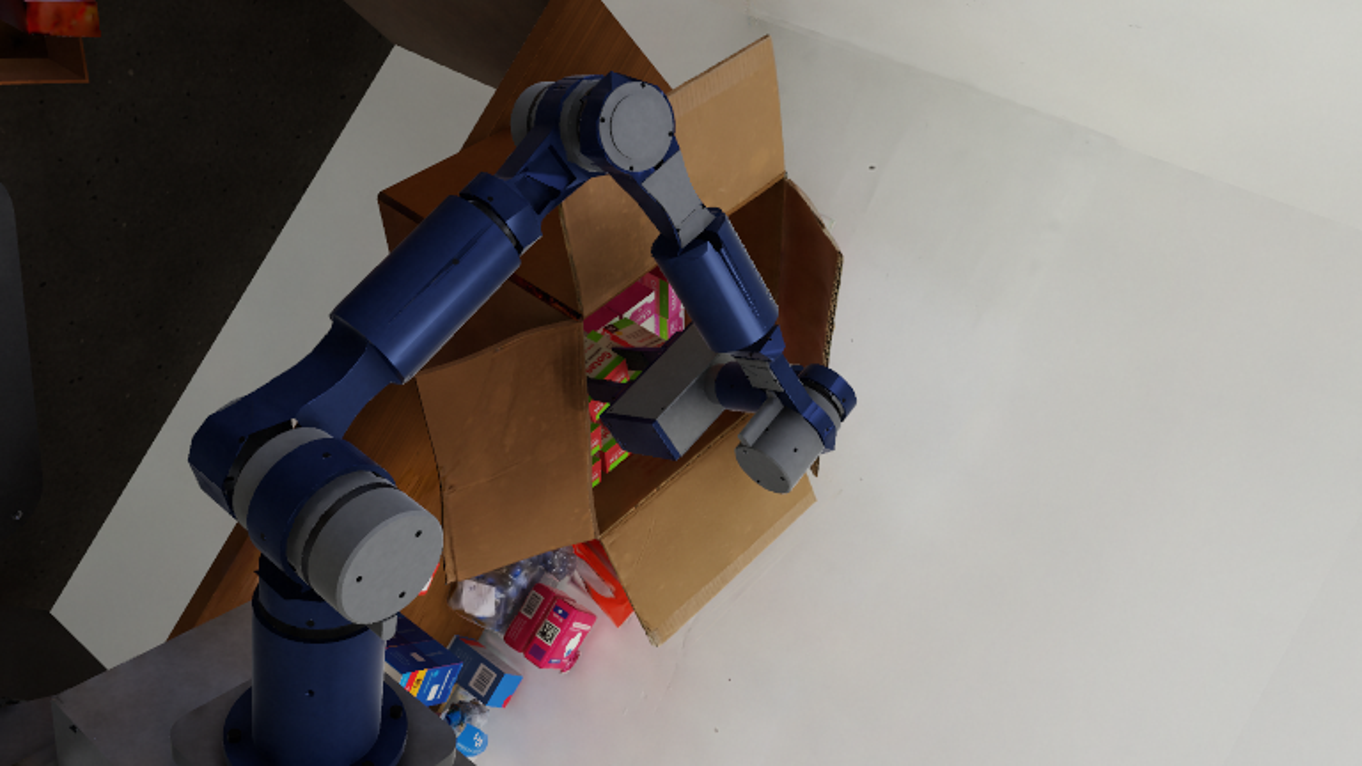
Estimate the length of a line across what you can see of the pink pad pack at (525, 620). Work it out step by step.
Actual size ≈ 9.9 cm
Edges: (503, 641), (558, 590)
Size in the image = sqrt((558 - 503)^2 + (641 - 590)^2) = 75 px
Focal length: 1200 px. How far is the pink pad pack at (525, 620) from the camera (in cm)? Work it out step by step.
Distance = focal length * actual size / size in the image = 1200 * 9.9 / 75 = 158.4 cm
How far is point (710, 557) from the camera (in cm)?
138.3
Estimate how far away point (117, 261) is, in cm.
189.6
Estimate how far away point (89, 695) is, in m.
0.853
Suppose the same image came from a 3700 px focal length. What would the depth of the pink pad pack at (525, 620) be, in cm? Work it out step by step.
Distance = focal length * actual size / size in the image = 3700 * 9.9 / 75 = 488.4 cm
